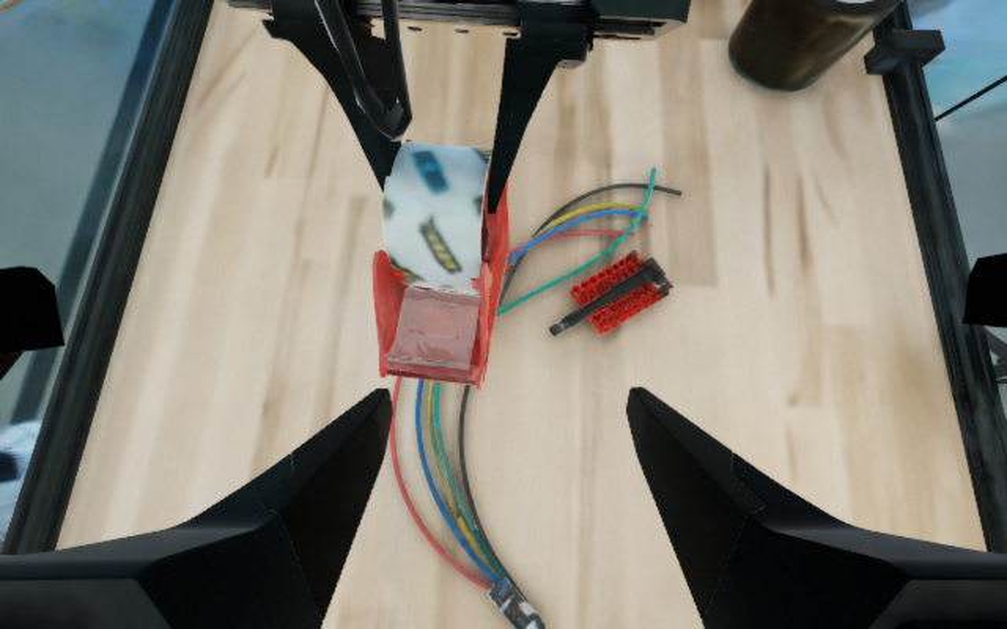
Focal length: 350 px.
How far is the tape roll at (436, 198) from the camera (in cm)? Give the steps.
True span ≈ 12.5 cm
Edges: (424, 379), (455, 146)
Span in the image = √((455 − 424)² + (379 − 146)²) = 235 px
Distance = focal length × true span / span in the image = 350 × 12.5 / 235 = 18.6 cm
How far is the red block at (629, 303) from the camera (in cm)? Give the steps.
True span ≈ 6.3 cm
Edges: (593, 327), (656, 287)
Span in the image = √((656 − 593)² + (327 − 287)²) = 75 px
Distance = focal length × true span / span in the image = 350 × 6.3 / 75 = 29.4 cm
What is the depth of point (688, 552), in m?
0.085
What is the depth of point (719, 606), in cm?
7.5
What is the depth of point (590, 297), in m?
0.313
